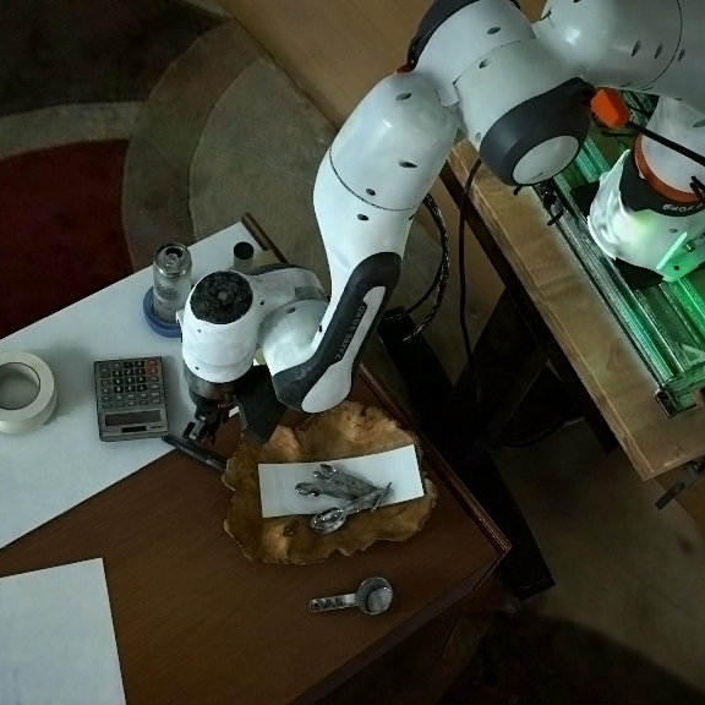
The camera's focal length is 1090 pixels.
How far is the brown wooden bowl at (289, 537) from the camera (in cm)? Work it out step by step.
Real span ≈ 29.3 cm
Opposite edges: (230, 507), (422, 457)
Span in the image = sqrt((422 - 230)^2 + (507 - 457)^2) = 198 px
Depth = focal length * real span / span in the image = 1090 * 29.3 / 198 = 161.3 cm
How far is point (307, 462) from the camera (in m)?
1.626
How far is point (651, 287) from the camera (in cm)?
147.4
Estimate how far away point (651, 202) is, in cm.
137.2
